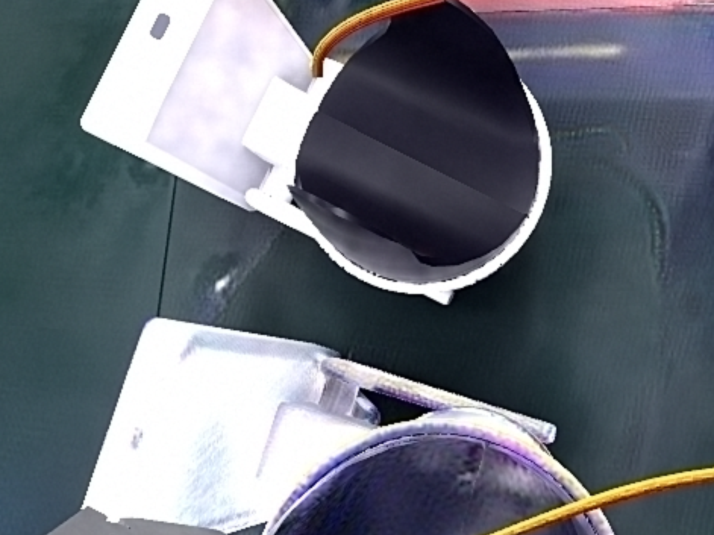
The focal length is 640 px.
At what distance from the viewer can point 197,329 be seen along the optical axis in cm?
27.7

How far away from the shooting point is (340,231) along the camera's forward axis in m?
0.223

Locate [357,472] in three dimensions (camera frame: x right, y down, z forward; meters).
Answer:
(0.001, 0.054, 0.169)

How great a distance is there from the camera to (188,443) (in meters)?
0.278

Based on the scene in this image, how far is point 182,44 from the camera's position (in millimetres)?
291

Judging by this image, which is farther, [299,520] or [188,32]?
[188,32]

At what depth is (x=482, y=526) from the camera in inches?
6.80

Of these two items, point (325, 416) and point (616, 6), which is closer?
point (325, 416)

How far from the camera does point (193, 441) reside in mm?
280

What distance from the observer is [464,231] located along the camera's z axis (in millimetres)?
263

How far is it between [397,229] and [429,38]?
0.073 m

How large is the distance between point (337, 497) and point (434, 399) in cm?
16.0

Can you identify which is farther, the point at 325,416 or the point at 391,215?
the point at 325,416

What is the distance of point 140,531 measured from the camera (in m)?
0.151

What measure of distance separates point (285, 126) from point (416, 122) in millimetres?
106

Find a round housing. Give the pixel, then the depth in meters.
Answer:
[437,141], 0.274 meters

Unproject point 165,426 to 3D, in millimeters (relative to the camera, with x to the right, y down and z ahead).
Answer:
(-71, 63, 266)

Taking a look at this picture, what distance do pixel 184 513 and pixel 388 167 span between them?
6.71 inches
